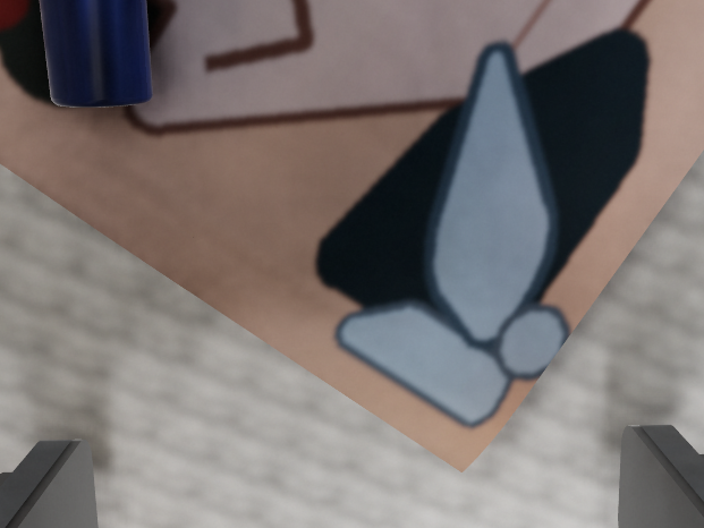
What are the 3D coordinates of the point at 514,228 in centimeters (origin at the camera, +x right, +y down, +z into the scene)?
(2.6, -0.6, 14.5)

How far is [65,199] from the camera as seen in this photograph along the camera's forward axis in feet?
0.479

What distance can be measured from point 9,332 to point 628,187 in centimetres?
10.5

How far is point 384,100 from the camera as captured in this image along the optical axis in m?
0.139

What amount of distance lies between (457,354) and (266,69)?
5.6 centimetres

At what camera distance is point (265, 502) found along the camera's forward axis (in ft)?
0.530

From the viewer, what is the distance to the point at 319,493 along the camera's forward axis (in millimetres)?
161

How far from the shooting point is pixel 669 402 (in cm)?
15.7

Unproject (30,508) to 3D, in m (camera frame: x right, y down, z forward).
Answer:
(-0.042, 0.032, 0.117)

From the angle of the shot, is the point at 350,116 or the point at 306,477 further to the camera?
the point at 306,477

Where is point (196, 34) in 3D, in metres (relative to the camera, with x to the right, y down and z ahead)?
(-0.023, -0.035, 0.137)

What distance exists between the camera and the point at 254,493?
0.161 meters

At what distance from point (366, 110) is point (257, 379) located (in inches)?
1.97

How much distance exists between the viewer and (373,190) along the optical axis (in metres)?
0.143

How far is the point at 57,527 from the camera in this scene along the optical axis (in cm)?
12.7

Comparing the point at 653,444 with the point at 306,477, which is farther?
the point at 306,477

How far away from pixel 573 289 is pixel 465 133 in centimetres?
3.2

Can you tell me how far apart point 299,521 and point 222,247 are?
0.053 m

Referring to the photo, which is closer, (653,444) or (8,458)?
(653,444)

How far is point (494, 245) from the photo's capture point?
0.478 feet

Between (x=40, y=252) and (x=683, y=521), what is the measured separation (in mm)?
106
